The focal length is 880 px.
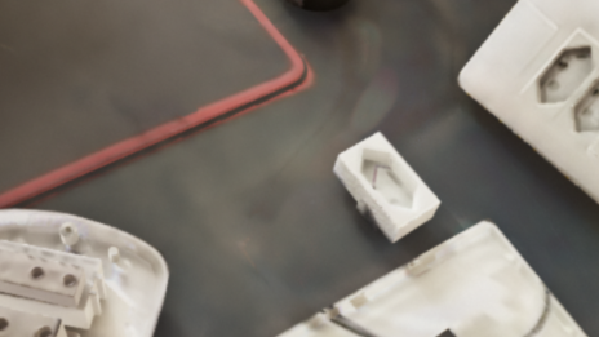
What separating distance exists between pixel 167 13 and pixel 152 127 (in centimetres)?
6.9

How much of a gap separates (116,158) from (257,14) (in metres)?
0.111

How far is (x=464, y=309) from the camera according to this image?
37.5 cm

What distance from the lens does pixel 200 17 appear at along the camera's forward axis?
436 millimetres

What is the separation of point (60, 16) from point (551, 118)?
0.783 ft

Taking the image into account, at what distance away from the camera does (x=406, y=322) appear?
1.204ft

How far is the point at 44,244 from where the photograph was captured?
0.350m

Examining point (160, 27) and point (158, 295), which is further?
point (160, 27)

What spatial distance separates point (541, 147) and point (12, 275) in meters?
0.247

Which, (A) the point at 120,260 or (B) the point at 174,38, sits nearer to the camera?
(A) the point at 120,260

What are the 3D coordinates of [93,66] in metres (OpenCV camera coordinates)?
(-0.096, -0.047, 0.407)

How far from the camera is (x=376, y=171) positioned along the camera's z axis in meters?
0.396

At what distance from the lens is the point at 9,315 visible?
291mm

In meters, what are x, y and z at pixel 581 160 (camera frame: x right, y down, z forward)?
(0.131, -0.004, 0.412)

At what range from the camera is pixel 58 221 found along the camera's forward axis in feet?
1.162

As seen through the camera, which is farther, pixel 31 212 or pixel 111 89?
pixel 111 89

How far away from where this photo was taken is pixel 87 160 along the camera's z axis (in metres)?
0.380
